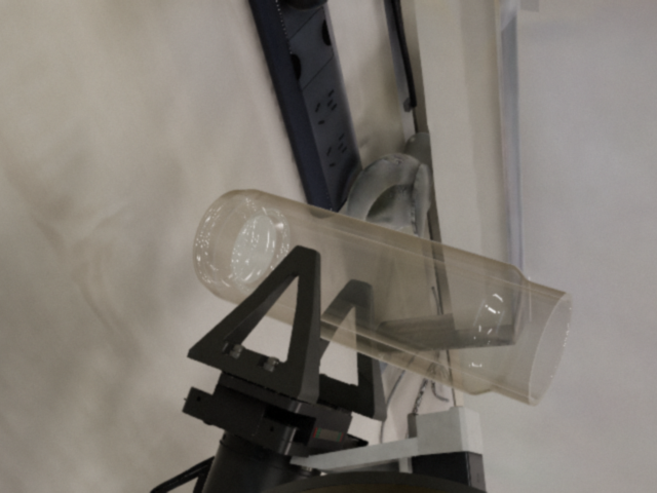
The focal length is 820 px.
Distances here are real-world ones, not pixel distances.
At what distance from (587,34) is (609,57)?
17 mm

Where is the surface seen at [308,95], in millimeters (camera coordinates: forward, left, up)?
(568, 14, 105)

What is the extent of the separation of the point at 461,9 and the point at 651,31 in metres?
0.106

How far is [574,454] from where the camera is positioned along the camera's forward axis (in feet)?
2.496

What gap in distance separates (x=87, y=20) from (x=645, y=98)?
0.296 m

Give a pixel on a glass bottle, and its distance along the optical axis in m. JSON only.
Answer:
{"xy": [516, 325], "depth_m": 0.375}

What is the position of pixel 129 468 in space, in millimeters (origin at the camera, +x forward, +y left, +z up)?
(544, 132, -148)

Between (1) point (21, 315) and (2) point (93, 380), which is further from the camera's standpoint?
(2) point (93, 380)

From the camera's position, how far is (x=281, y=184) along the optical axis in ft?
1.976

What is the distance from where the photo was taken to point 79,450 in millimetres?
497

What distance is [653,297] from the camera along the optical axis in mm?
549

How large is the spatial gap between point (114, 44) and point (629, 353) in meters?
0.424

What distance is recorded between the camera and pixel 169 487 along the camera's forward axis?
452 mm

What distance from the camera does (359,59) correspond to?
646 mm

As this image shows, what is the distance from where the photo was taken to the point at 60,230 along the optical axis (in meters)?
0.435

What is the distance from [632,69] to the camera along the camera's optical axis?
0.430 m

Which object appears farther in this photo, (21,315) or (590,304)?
(590,304)

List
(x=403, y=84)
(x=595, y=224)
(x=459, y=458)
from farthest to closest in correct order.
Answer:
(x=403, y=84), (x=595, y=224), (x=459, y=458)
